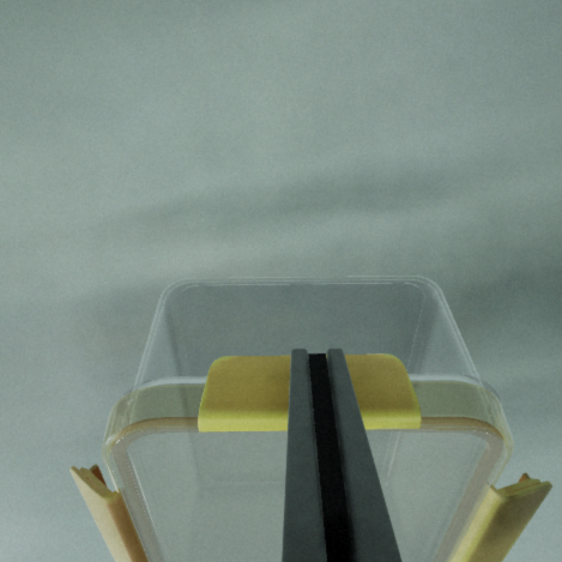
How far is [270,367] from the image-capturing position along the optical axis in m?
0.185

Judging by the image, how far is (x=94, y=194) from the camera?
0.207m

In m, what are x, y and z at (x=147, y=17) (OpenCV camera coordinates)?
(-0.038, -0.076, 0.166)

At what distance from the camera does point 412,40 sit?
17.3 cm

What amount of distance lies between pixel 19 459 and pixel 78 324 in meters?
0.129

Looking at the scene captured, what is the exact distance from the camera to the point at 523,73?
0.592ft

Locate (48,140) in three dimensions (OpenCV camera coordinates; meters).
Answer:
(-0.078, -0.047, 0.192)

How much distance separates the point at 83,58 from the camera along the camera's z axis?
6.85 inches

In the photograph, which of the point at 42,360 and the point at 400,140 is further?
the point at 42,360

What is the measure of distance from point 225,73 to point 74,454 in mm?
243

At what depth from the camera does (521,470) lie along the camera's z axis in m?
0.348

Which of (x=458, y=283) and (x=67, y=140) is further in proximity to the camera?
(x=458, y=283)

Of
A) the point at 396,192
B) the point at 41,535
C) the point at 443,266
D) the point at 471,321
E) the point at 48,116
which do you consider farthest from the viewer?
the point at 41,535

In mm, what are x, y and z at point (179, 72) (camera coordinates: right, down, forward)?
(-31, -64, 178)

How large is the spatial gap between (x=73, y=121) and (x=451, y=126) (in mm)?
124

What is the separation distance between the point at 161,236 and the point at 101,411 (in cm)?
12.5

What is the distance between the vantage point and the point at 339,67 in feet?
0.583

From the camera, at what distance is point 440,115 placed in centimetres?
18.9

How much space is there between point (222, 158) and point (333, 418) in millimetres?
107

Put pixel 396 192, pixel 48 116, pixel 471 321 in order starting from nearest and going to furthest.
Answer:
pixel 48 116 → pixel 396 192 → pixel 471 321

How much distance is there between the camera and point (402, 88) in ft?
0.599

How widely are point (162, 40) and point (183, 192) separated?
0.054 metres

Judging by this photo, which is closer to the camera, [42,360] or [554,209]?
[554,209]
